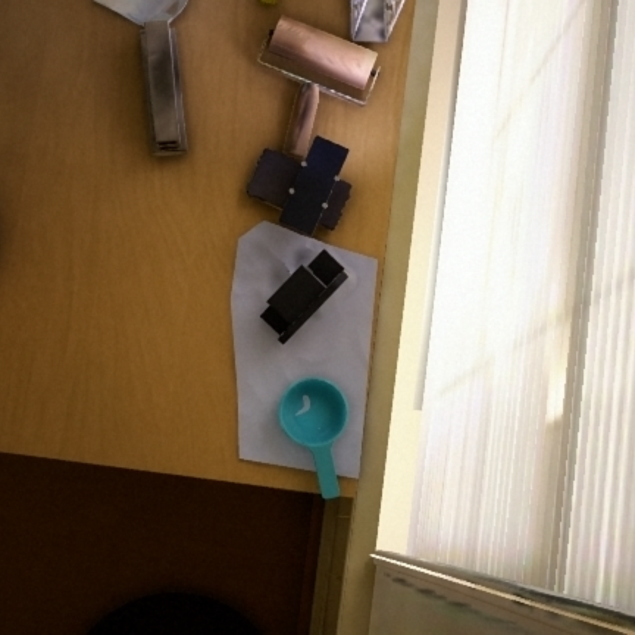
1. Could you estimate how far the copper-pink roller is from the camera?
Around 1.40 meters.
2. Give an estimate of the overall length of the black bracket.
Around 0.10 meters.
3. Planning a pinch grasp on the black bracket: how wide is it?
Around 0.04 meters.
